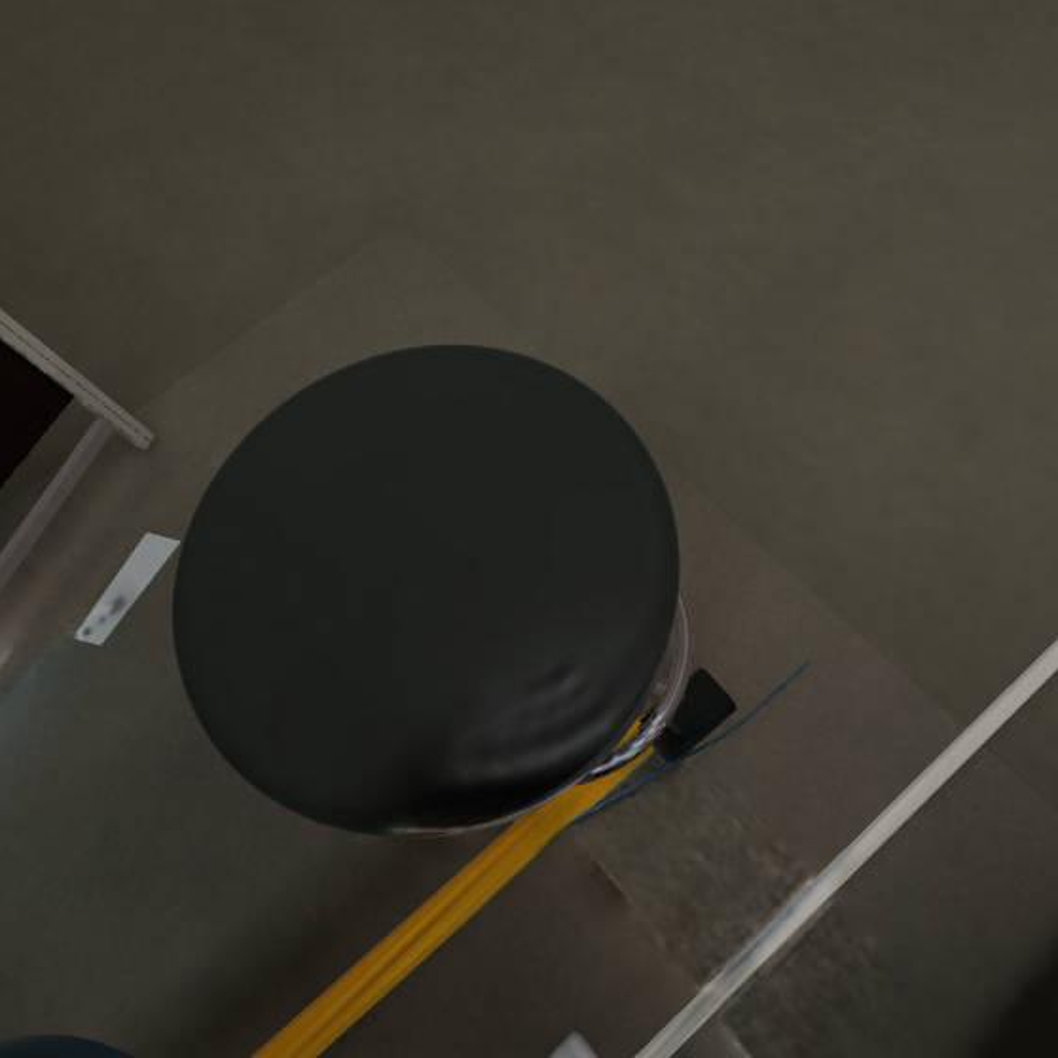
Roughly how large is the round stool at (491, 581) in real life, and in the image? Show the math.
Physical span ≈ 29.9 cm
Edge pixels: (172, 630), (680, 553)
Apparent span = √((680 - 172)² + (630 - 553)²) = 514 px
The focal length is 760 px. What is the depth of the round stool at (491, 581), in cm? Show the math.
Distance from the camera = focal length × physical span / apparent span = 760 × 29.9 / 514 = 44.2 cm
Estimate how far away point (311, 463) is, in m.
0.476
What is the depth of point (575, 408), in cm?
47.9
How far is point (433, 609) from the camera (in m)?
0.428
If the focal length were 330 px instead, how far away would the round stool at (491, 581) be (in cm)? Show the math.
Distance from the camera = focal length × physical span / apparent span = 330 × 29.9 / 514 = 19.2 cm
